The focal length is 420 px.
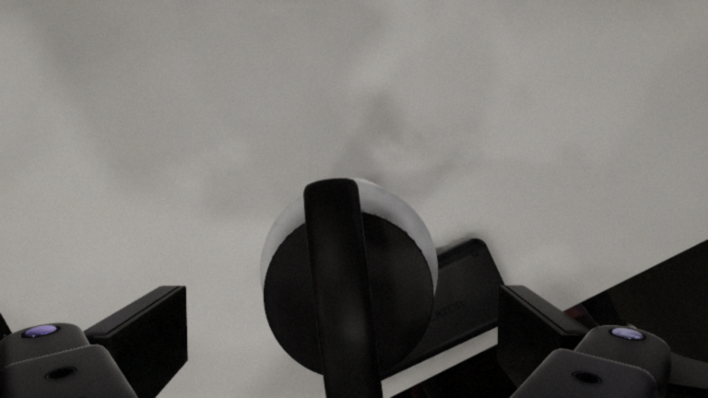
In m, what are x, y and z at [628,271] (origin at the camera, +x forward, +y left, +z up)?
(0.411, -0.268, -0.071)

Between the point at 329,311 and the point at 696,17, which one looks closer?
the point at 329,311

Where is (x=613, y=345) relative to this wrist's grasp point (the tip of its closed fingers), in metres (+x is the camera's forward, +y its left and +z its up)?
(-0.063, -0.044, 0.010)

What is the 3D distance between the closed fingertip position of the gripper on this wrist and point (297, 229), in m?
0.046

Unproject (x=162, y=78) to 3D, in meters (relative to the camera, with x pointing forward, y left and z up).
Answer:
(0.397, 0.180, 0.114)

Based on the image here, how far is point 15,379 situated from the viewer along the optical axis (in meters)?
0.047

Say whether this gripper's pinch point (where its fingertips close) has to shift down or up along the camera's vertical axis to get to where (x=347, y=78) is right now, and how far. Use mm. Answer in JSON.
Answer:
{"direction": "up", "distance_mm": 147}

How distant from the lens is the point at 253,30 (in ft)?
1.297

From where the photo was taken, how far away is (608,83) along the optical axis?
0.400m

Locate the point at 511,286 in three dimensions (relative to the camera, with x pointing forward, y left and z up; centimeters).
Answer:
(11.2, -4.2, -2.3)

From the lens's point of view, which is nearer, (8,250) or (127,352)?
(127,352)

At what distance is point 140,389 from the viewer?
9.0 centimetres

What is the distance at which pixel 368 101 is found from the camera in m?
0.400

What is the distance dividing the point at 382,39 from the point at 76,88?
293 millimetres

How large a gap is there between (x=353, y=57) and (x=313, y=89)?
4.8 centimetres

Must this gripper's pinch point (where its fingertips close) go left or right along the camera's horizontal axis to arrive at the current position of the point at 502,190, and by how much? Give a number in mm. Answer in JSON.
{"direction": "right", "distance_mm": 147}

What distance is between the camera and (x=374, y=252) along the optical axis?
0.167 m

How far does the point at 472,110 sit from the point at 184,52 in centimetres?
27.7

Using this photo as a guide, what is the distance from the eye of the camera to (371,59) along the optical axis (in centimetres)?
39.8

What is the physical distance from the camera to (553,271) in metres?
0.411

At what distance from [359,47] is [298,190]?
147 mm

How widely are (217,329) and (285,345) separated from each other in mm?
274

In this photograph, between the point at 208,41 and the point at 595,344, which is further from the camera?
the point at 208,41

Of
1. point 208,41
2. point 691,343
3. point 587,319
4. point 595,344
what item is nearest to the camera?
point 595,344

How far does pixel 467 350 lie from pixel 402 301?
28.5 cm

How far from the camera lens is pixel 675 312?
3.820 feet

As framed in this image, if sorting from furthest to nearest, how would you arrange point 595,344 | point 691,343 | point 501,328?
1. point 691,343
2. point 501,328
3. point 595,344
